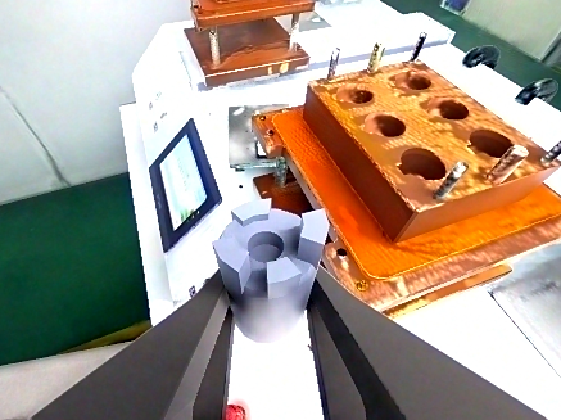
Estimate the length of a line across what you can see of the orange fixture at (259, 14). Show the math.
True size ≈ 18.4 cm
Edge pixels: (190, 8), (298, 18)
Size in the image = √((298 - 190)² + (18 - 8)²) = 108 px
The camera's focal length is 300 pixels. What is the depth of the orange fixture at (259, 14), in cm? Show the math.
Depth = focal length · true size / size in the image = 300 · 18.4 / 108 = 51.1 cm
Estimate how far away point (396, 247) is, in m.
0.200
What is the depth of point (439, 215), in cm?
18.4
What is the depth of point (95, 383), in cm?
4.7
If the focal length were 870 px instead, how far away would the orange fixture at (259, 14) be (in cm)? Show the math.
Depth = focal length · true size / size in the image = 870 · 18.4 / 108 = 148.2 cm
